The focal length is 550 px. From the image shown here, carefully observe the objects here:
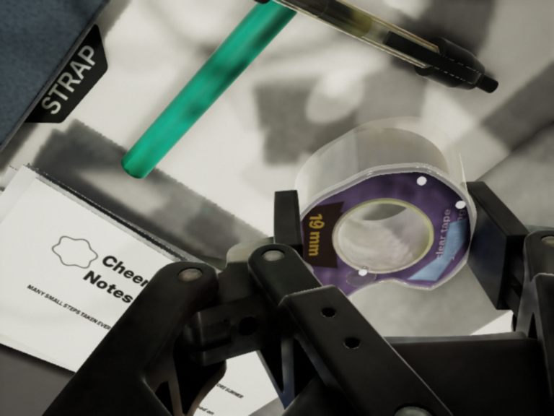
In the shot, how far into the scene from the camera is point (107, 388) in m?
0.089

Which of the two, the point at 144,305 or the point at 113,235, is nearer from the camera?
the point at 144,305

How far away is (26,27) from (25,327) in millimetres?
119

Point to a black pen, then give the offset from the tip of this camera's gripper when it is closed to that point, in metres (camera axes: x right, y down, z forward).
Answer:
(430, 54), offset (0.014, -0.046, -0.011)

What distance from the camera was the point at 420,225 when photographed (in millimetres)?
168

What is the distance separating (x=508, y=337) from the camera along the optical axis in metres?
0.100

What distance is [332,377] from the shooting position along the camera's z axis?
0.084 m

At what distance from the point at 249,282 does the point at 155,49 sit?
9.2cm

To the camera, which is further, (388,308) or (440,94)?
(388,308)

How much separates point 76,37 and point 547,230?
0.415 ft

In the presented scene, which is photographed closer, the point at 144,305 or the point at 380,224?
the point at 144,305

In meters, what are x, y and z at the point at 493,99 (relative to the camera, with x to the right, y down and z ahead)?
(0.077, -0.038, 0.195)

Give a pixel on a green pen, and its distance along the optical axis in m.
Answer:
(273, 16), 0.159 m

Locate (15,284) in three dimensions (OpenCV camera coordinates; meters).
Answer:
(-0.093, 0.027, 0.195)

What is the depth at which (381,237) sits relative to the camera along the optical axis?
0.178m

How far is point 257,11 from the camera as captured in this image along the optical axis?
0.160 m

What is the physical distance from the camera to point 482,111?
19.8 centimetres

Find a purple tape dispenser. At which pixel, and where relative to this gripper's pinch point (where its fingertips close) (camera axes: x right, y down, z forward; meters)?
(340, 247), offset (-0.012, 0.011, -0.010)

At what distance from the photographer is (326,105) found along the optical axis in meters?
0.193

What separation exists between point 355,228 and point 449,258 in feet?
0.103
